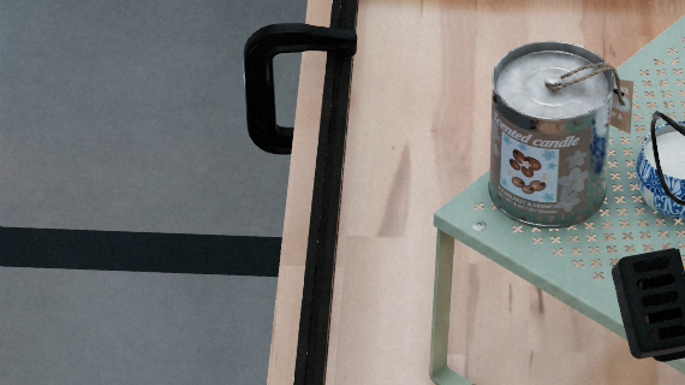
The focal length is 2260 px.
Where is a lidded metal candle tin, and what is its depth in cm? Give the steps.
Pixel: (538, 157)
Edges: (490, 157), (606, 162)
Span in pixels = √((606 − 490)² + (162 − 157)²) = 116 px
True span ≈ 7.3 cm
Depth = focal length × true span / span in pixels = 2260 × 7.3 / 116 = 142.2 cm
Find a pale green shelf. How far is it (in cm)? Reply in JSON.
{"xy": [514, 255], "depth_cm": 140.5}
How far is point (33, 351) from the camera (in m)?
2.669
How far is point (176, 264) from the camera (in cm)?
277.8
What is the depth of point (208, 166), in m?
2.909
